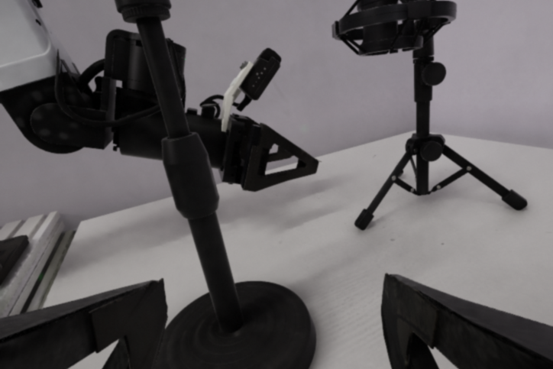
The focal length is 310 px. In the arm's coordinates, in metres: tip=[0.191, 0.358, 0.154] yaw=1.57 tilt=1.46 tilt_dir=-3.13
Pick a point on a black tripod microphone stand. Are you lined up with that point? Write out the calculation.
Black tripod microphone stand: at (380, 19)
Spot straight below the gripper: below the picture
Offset right in the picture ≈ 0.079 m
Offset up in the picture ≈ 0.169 m
Picture right, in the arm's axes = (cos(yaw), sin(yaw)) = (cos(1.57), sin(1.57)) = (0.001, 1.000)
Picture up, in the arm's axes = (-sin(yaw), cos(yaw)) = (-1.000, 0.001)
Move = offset right · picture right + offset up · picture up = 0.079 · (0.001, 1.000) + 0.169 · (-1.000, 0.001) = (-0.169, 0.079) m
New position = tip + move = (0.191, 0.358) + (-0.169, 0.079) = (0.022, 0.437) m
Length of the move = √((-0.169)² + 0.079²) = 0.187 m
Lined up (within 0.02 m)? 0.187 ≥ 0.02, so no
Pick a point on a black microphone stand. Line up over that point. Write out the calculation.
Black microphone stand: at (242, 358)
Spot straight below the gripper: below the picture
Offset right in the picture ≈ -0.039 m
Offset up in the picture ≈ 0.061 m
Picture right, in the arm's axes = (cos(yaw), sin(yaw)) = (cos(1.57), sin(1.57)) = (0.001, 1.000)
Picture up, in the arm's axes = (-sin(yaw), cos(yaw)) = (-1.000, 0.001)
Move = offset right · picture right + offset up · picture up = -0.039 · (0.001, 1.000) + 0.061 · (-1.000, 0.001) = (-0.061, -0.039) m
New position = tip + move = (0.191, 0.358) + (-0.061, -0.039) = (0.130, 0.319) m
Length of the move = √((-0.061)² + (-0.039)²) = 0.072 m
Already lined up (within 0.02 m)? 0.072 ≥ 0.02, so no
